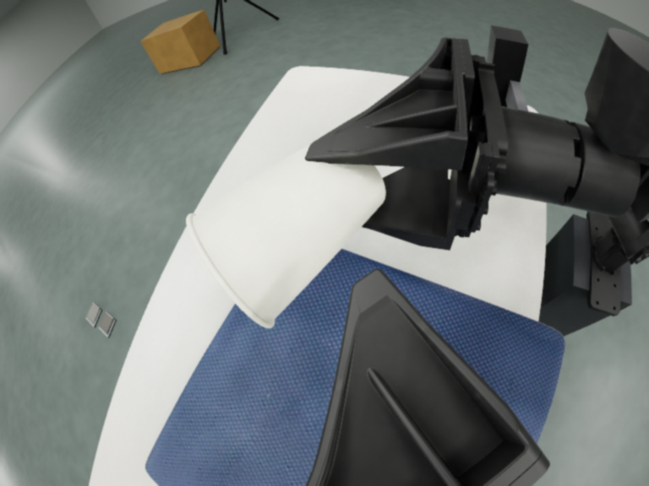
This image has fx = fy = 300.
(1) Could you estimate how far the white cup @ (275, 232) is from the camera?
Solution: ~5.4 in.
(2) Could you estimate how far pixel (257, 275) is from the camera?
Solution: ~5.3 in.
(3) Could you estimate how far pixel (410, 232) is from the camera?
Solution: ~7.5 in.
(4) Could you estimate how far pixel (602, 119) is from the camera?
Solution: ~3.9 in.
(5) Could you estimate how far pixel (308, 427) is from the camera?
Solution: ~11.6 in.
